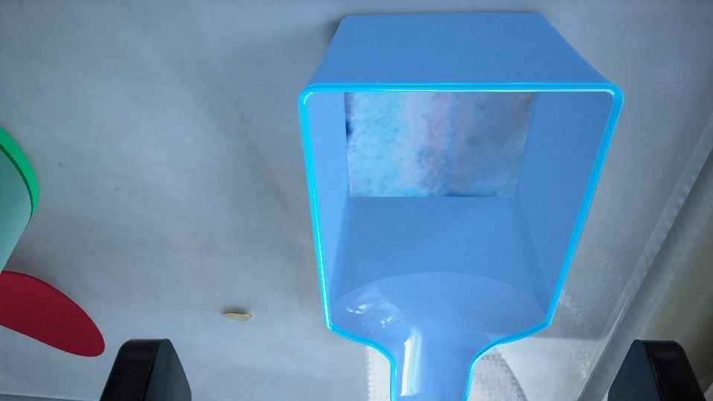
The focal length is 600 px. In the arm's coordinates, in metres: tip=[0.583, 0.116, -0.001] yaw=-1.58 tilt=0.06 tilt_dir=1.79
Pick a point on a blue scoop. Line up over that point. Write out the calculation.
Blue scoop: pixel (373, 139)
Going straight down, the gripper lands at: (406, 124)
Gap right in the picture ≈ -0.008 m
Gap up in the picture ≈ -0.005 m
Picture right, in the arm's axes = (cos(yaw), sin(yaw)) = (cos(-1.58), sin(-1.58)) = (-0.009, -1.000)
Picture up, in the arm's axes = (-sin(yaw), cos(yaw)) = (1.000, -0.009)
Move = gap right × picture right + gap up × picture up = -0.008 × (-0.009, -1.000) + (-0.005) × (1.000, -0.009) = (-0.005, 0.008) m
Goal = tip + move = (0.583, 0.116) + (-0.005, 0.008) = (0.578, 0.124) m
Distance to move = √((-0.005)² + 0.008²) = 0.009 m
Lined up to begin with (within 0.02 m)? 0.009 < 0.02, so yes
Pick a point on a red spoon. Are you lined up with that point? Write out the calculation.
Red spoon: pixel (61, 331)
Going straight down, the gripper lands at: (406, 124)
Gap right in the picture ≈ -0.130 m
Gap up in the picture ≈ -0.100 m
Picture right, in the arm's axes = (cos(yaw), sin(yaw)) = (cos(-1.58), sin(-1.58)) = (-0.009, -1.000)
Picture up, in the arm's axes = (-sin(yaw), cos(yaw)) = (1.000, -0.009)
Move = gap right × picture right + gap up × picture up = -0.130 × (-0.009, -1.000) + (-0.100) × (1.000, -0.009) = (-0.099, 0.131) m
Goal = tip + move = (0.583, 0.116) + (-0.099, 0.131) = (0.484, 0.247) m
Distance to move = √((-0.099)² + 0.131²) = 0.164 m
Lined up (within 0.02 m)? 0.164 ≥ 0.02, so no
